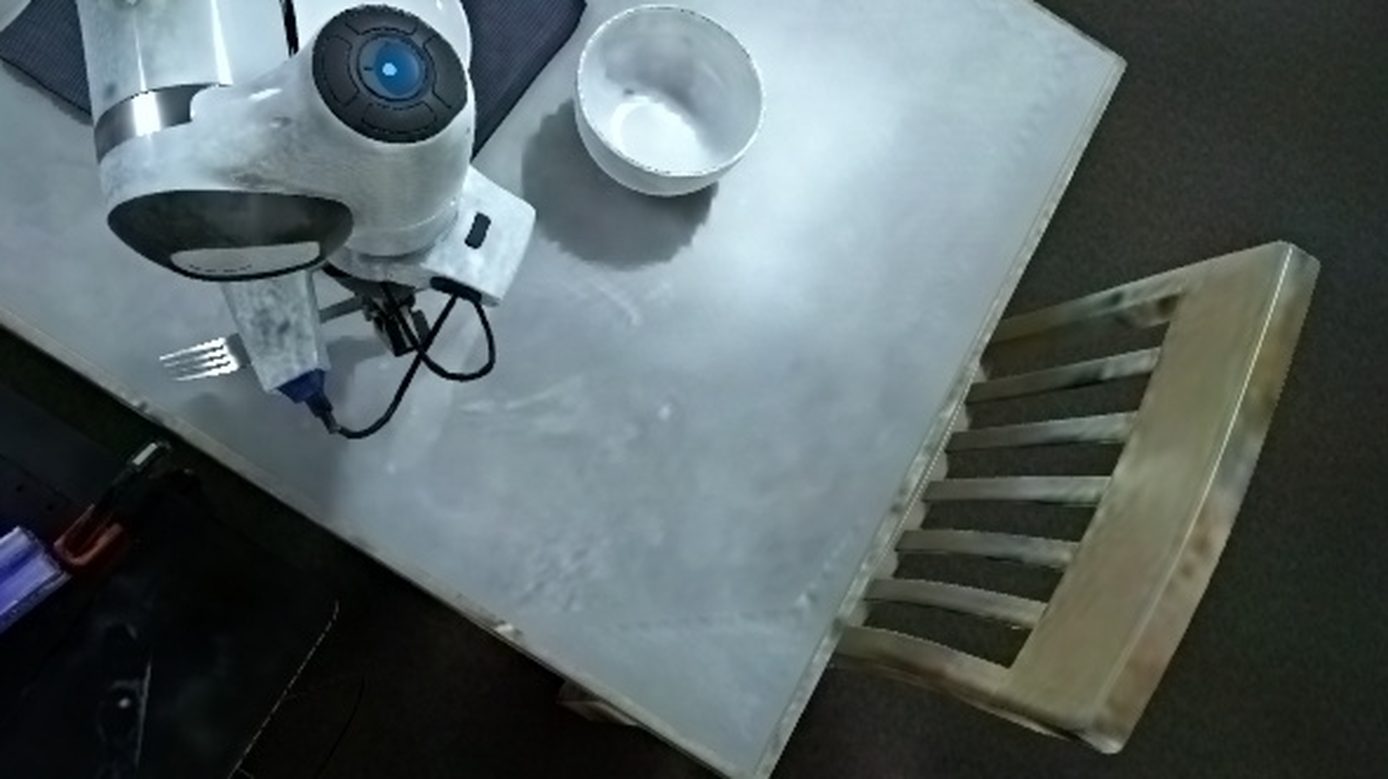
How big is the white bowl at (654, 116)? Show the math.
Actual span ≈ 15.5 cm
Opposite edges: (573, 99), (765, 99)
Span in the image = 765 − 573 = 192 px
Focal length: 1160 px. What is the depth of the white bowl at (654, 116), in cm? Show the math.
Depth = focal length × actual span / span in the image = 1160 × 15.5 / 192 = 93.6 cm
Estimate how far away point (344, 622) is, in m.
1.556
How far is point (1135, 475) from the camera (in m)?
0.903
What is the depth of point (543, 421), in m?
0.902
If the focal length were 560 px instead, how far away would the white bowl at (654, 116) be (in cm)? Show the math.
Depth = focal length × actual span / span in the image = 560 × 15.5 / 192 = 45.2 cm
